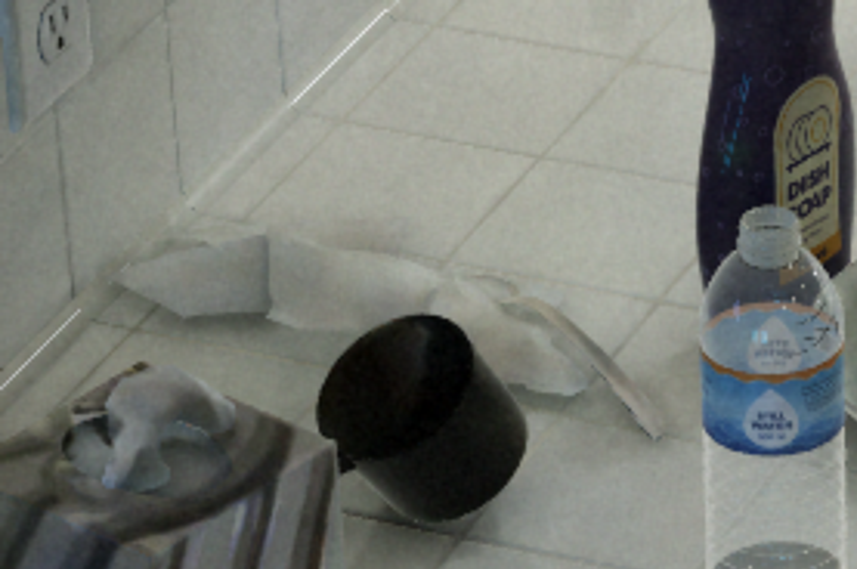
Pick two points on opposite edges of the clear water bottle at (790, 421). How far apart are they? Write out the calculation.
Actual size: about 6.0 cm
Edges: (702, 423), (844, 420)
Size in the image = sqrt((844 - 702)^2 + (423 - 420)^2) = 142 px
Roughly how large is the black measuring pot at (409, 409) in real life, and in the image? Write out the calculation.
Actual size: about 9.5 cm
Edges: (355, 342), (481, 506)
Size in the image = sqrt((481 - 355)^2 + (506 - 342)^2) = 207 px
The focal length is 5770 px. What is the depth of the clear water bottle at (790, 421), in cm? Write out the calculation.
Distance = focal length * actual size / size in the image = 5770 * 6.0 / 142 = 243.8 cm
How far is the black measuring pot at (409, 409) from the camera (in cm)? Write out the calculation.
Distance = focal length * actual size / size in the image = 5770 * 9.5 / 207 = 264.8 cm
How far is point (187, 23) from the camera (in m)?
2.809
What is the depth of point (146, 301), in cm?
277.1
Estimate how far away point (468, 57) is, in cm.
298.0
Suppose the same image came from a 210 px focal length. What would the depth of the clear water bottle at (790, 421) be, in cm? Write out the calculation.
Distance = focal length * actual size / size in the image = 210 * 6.0 / 142 = 8.9 cm
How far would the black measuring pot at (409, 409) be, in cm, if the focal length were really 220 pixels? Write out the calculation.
Distance = focal length * actual size / size in the image = 220 * 9.5 / 207 = 10.1 cm
